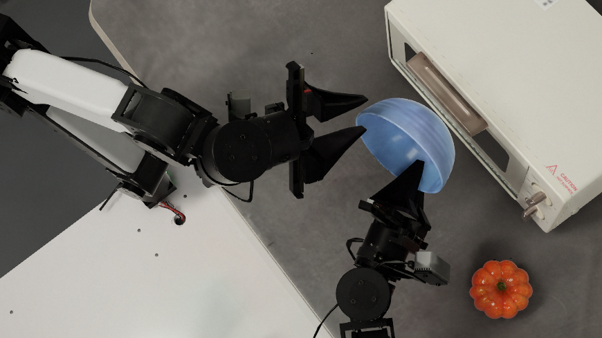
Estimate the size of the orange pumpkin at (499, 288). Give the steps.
True size ≈ 8.2 cm
Edge pixels: (475, 271), (525, 307)
Size in pixels = √((525 − 475)² + (307 − 271)²) = 62 px
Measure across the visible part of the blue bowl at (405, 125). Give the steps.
True size ≈ 12.2 cm
Edge pixels: (374, 104), (448, 178)
Size in pixels = √((448 − 374)² + (178 − 104)²) = 105 px
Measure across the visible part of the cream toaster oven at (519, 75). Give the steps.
True size ≈ 26.0 cm
Edge pixels: (453, 132), (597, 11)
Size in pixels = √((597 − 453)² + (132 − 11)²) = 188 px
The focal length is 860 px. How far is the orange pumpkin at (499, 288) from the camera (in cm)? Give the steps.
Depth = focal length × true size / size in pixels = 860 × 8.2 / 62 = 113.7 cm
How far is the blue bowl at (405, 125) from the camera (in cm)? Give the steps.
Depth = focal length × true size / size in pixels = 860 × 12.2 / 105 = 99.9 cm
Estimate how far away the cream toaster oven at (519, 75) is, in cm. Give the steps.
Depth = focal length × true size / size in pixels = 860 × 26.0 / 188 = 118.9 cm
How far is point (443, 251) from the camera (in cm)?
127.6
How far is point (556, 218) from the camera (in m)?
1.146
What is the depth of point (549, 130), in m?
1.091
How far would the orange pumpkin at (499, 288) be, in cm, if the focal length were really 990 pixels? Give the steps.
Depth = focal length × true size / size in pixels = 990 × 8.2 / 62 = 130.9 cm
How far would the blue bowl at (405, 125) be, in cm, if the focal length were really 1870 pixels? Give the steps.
Depth = focal length × true size / size in pixels = 1870 × 12.2 / 105 = 217.3 cm
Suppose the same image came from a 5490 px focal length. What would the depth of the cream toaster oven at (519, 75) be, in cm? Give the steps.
Depth = focal length × true size / size in pixels = 5490 × 26.0 / 188 = 759.3 cm
